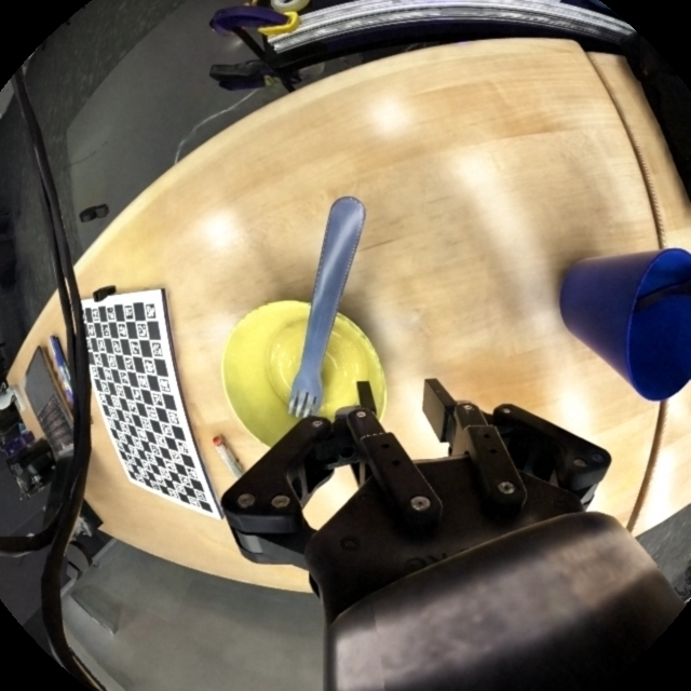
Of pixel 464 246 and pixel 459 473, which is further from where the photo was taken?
pixel 464 246

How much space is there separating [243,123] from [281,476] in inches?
10.11

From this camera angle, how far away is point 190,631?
393 mm

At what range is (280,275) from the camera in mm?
220

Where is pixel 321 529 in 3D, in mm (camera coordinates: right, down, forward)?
(-6, 47, 66)

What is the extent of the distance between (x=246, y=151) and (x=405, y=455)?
0.792ft

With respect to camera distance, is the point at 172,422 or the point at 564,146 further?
the point at 172,422

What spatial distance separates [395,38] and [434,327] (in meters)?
0.303

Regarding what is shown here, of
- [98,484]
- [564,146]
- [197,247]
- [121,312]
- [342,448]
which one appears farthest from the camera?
[98,484]

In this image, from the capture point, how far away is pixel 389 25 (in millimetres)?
164

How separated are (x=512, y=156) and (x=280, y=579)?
59.8 cm

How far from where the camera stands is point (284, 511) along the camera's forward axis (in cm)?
6.9

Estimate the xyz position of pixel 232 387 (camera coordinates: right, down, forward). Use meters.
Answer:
(-0.085, 0.031, 0.211)

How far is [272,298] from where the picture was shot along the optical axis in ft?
0.745

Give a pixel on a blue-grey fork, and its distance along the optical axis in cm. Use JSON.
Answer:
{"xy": [341, 233], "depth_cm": 13.7}

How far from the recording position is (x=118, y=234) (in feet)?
0.802

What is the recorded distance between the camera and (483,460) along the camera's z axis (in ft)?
0.260

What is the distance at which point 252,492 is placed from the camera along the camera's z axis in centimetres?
7.5
